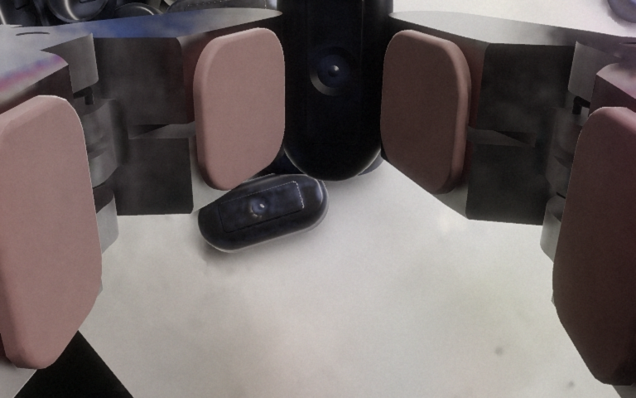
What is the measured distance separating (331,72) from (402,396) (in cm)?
15.8

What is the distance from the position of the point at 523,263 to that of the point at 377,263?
6.2cm

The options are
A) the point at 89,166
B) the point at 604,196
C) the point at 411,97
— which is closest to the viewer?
the point at 604,196

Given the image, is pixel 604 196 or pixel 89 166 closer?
pixel 604 196

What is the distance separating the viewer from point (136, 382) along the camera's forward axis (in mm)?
256

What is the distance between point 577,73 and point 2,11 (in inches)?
10.11

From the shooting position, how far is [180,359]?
0.256 m

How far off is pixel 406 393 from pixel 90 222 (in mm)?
196

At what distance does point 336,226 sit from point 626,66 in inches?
7.47

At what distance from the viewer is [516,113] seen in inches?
4.09

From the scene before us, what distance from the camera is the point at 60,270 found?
0.072 metres

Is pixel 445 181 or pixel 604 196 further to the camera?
pixel 445 181

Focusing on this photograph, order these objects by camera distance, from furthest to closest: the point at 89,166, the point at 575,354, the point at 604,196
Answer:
the point at 575,354, the point at 89,166, the point at 604,196

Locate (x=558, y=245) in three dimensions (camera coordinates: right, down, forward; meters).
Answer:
(0.033, 0.006, 0.081)

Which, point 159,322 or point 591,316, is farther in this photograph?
point 159,322

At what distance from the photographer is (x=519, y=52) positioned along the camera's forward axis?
0.100 meters

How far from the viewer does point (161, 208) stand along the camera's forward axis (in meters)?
0.113

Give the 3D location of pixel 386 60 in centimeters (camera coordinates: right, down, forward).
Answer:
(1.5, -3.0, 13.0)

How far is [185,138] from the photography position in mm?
108

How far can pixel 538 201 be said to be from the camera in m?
0.110

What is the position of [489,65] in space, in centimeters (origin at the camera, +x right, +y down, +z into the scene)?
(2.9, -2.3, 10.2)

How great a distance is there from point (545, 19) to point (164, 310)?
0.698 ft

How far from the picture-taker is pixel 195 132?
4.32 inches
